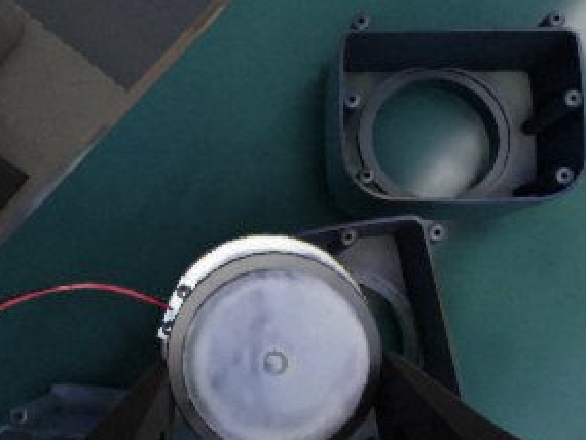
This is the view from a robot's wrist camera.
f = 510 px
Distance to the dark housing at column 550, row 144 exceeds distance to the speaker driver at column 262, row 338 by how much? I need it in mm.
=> The dark housing at column 550, row 144 is farther by 97 millimeters.
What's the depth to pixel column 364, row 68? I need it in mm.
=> Roughly 204 millimeters.
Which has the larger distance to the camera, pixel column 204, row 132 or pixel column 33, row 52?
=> Pixel column 33, row 52 is further.
